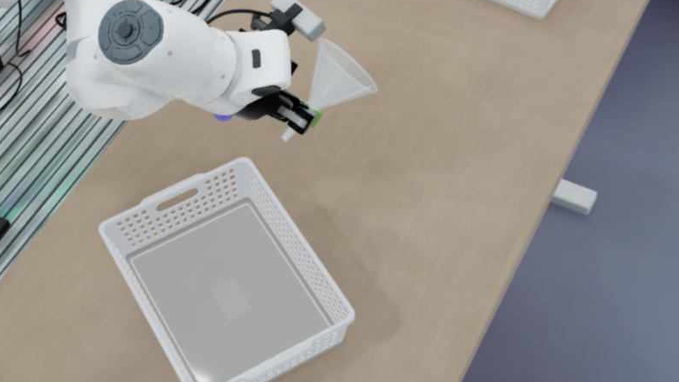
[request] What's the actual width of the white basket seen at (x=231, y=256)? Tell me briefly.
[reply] About 0.7 ft.
